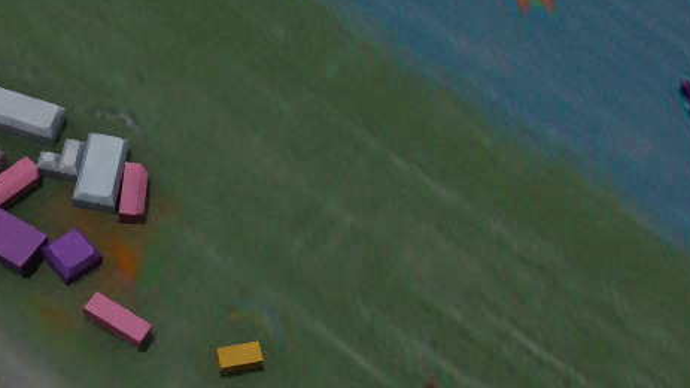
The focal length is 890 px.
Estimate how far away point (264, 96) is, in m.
0.205
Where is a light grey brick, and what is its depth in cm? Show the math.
Pixel: (105, 178)
Endpoints: (92, 210), (109, 135)
Apparent size = √((109 - 92)² + (210 - 135)²) = 77 px
Physical size ≈ 1.6 cm
Distance = focal length · physical size / apparent size = 890 · 1.6 / 77 = 18.5 cm
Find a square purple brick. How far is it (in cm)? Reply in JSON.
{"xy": [67, 266], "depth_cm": 16.7}
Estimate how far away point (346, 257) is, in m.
0.189
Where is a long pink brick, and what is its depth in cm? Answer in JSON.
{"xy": [12, 176], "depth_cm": 17.4}
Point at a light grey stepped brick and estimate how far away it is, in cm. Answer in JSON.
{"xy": [58, 164], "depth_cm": 17.9}
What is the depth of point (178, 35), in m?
0.207
